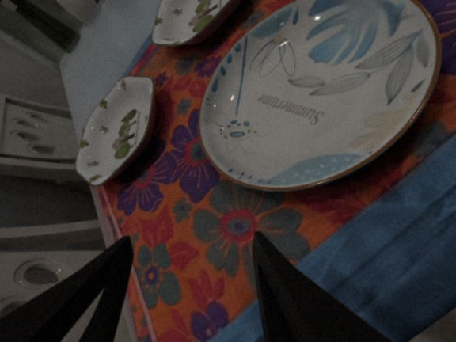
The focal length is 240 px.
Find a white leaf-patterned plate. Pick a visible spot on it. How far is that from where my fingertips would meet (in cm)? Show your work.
Where the fingertips would meet: at (192, 242), depth ≈ 11.9 cm
White leaf-patterned plate: at (309, 77), depth ≈ 23.6 cm
Ahead = object depth − fingertip depth = 23.6 − 11.9 = 11.7 cm
Right of the fingertips ≈ 10.5 cm
Down from the fingertips ≈ -12.7 cm
Straight-line distance = √(ahead² + right² + down²) = √(11.7² + 10.5² + (-12.7)²) = 20.2 cm
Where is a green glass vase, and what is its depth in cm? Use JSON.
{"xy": [70, 36], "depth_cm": 81.9}
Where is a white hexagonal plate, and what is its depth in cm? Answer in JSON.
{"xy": [108, 149], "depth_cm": 42.6}
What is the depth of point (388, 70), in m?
0.191
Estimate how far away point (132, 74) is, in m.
0.491
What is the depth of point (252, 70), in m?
0.280
